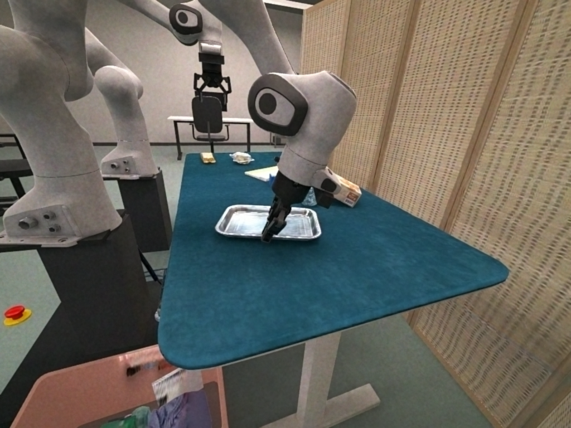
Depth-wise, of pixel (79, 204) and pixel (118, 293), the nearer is pixel (79, 204).
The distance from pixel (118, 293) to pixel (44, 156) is 35 centimetres.
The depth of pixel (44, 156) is 45 centimetres.
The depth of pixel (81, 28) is 43 centimetres.
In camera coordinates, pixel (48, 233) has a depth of 51 centimetres.
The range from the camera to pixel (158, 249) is 111 centimetres.
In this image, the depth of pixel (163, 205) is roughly 107 centimetres.
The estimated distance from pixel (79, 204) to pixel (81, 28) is 34 centimetres.
